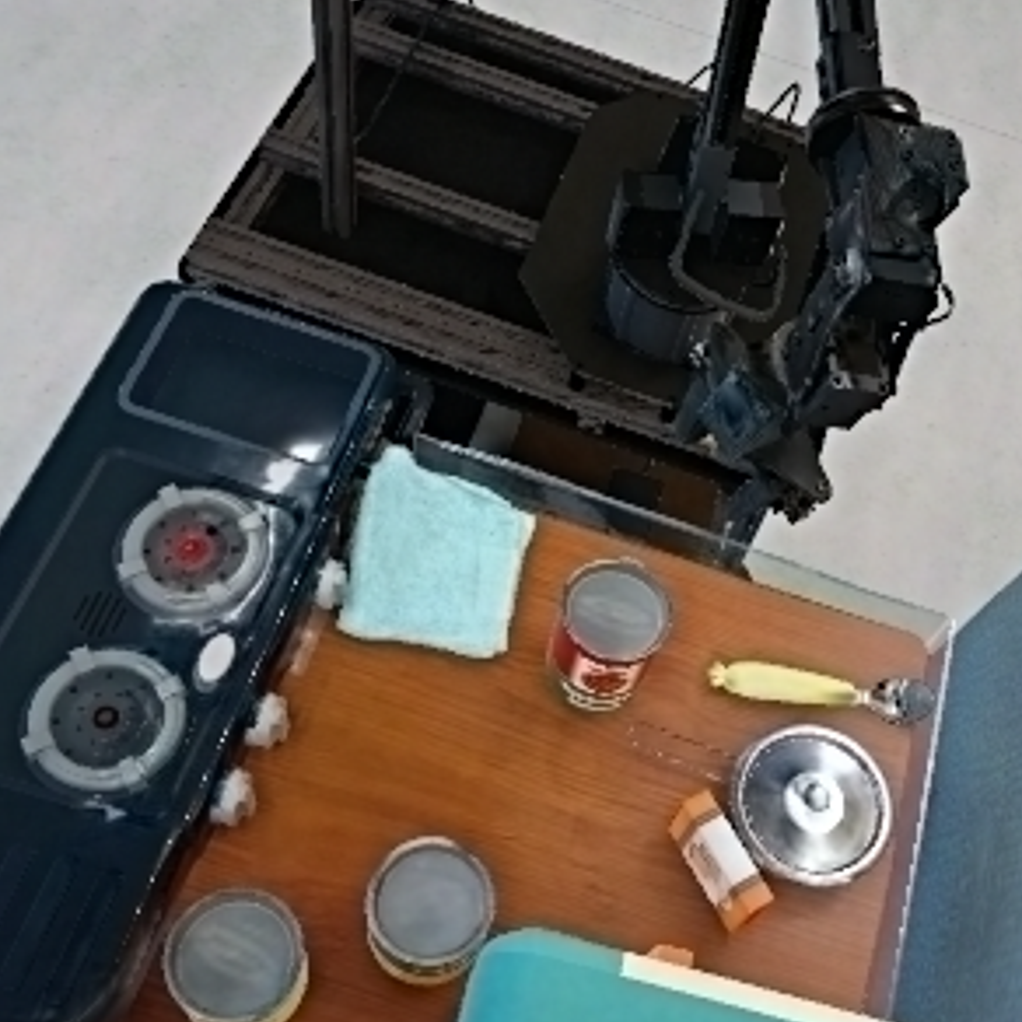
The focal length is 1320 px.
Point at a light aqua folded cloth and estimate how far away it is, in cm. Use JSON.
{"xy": [442, 544], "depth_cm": 84.8}
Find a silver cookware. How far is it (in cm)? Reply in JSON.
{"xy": [789, 820], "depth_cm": 78.0}
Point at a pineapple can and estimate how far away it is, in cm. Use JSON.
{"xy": [208, 950], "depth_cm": 67.1}
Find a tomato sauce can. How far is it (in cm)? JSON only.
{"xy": [617, 645], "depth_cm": 76.5}
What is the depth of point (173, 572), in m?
0.77
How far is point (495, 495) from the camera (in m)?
0.88
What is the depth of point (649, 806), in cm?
80.0
